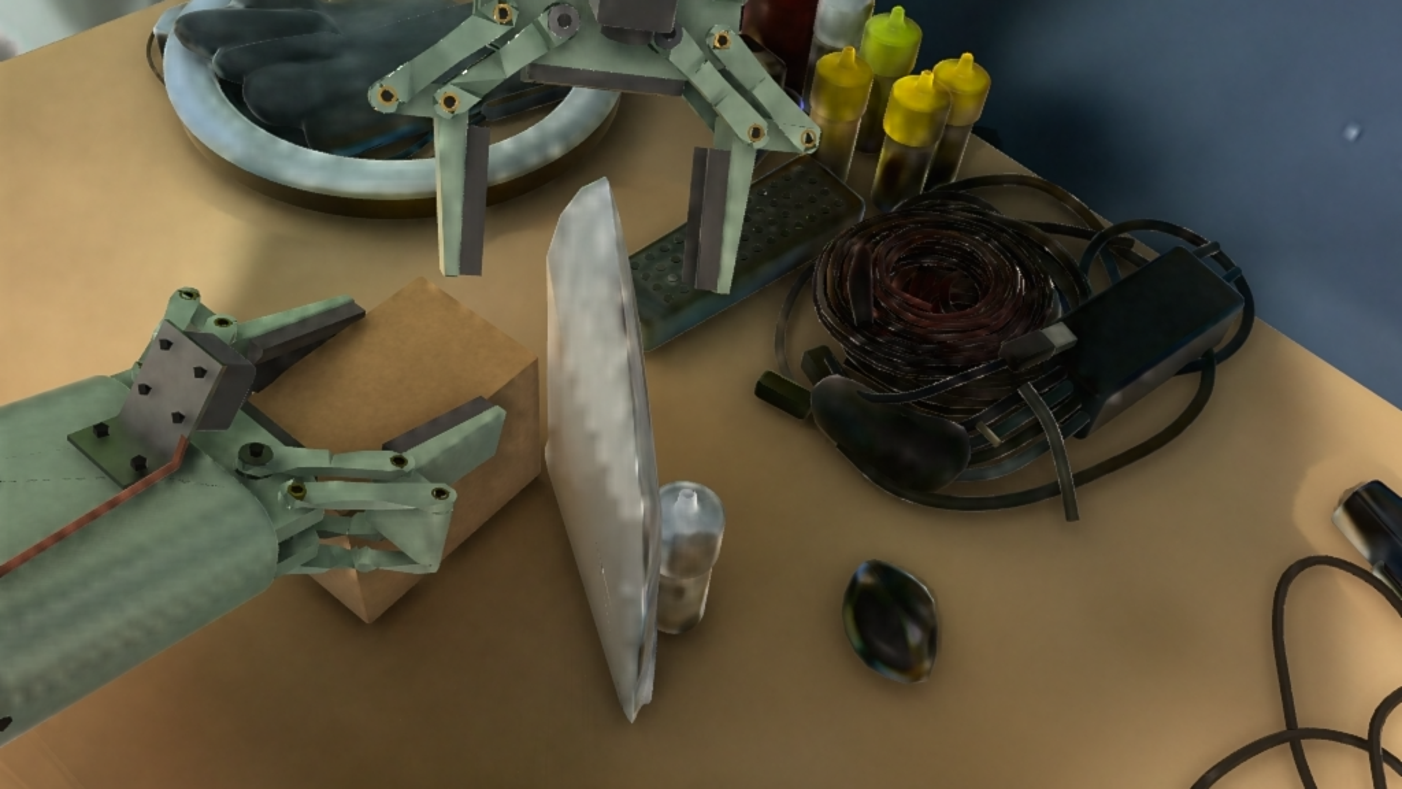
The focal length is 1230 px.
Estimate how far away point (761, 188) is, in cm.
64.4
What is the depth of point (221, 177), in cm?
64.4
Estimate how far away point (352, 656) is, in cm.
48.1
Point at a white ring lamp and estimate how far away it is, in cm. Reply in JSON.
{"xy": [385, 178], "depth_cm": 61.7}
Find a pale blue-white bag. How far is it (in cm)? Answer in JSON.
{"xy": [604, 423], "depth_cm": 39.1}
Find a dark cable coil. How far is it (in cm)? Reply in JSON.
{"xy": [871, 332], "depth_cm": 55.9}
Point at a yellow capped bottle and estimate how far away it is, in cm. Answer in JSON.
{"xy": [912, 137], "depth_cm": 62.4}
